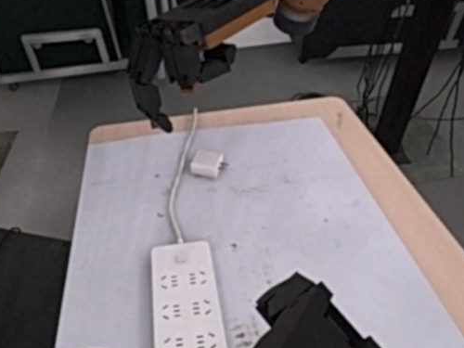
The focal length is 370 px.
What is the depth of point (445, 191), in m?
1.460
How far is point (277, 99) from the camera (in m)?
2.042
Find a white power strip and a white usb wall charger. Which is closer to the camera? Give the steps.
White power strip: pixel (183, 278), depth ≈ 51.0 cm
White usb wall charger: pixel (205, 166), depth ≈ 68.0 cm
Compare the depths: 51.0 < 68.0
Closer: white power strip
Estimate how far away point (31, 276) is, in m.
0.872
